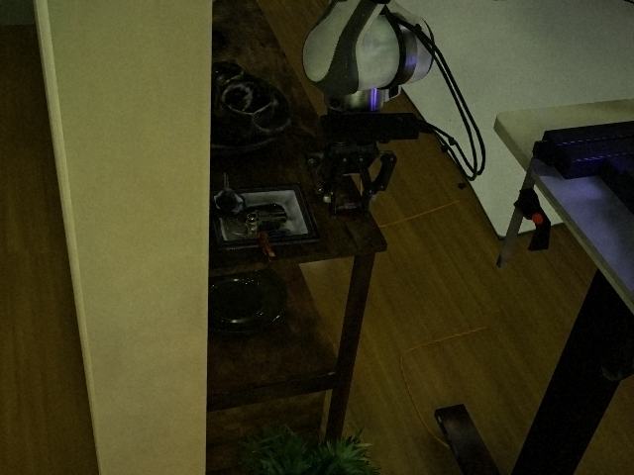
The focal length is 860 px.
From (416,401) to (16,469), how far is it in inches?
36.11

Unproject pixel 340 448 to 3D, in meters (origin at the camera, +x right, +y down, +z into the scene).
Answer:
(0.038, 0.341, 1.392)

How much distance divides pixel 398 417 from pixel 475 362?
10.95 inches

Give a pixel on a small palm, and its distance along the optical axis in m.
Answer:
(342,451), 1.394 m

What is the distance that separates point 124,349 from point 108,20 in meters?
0.363

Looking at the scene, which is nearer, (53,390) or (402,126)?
(402,126)

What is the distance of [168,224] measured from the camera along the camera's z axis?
77.8 centimetres

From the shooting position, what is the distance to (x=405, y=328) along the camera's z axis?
225.4 cm

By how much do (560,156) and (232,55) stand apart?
2.377 ft

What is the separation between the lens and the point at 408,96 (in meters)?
3.107

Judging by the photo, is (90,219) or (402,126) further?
(402,126)

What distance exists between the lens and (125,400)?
921 mm

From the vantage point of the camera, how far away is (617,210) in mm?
1272

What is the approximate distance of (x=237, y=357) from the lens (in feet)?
5.174

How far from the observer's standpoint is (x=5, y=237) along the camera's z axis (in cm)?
237.1

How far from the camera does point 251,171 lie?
1451 mm

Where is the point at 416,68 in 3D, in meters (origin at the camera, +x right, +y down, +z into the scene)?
(0.131, -0.223, 1.136)

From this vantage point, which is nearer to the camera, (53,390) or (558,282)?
(53,390)
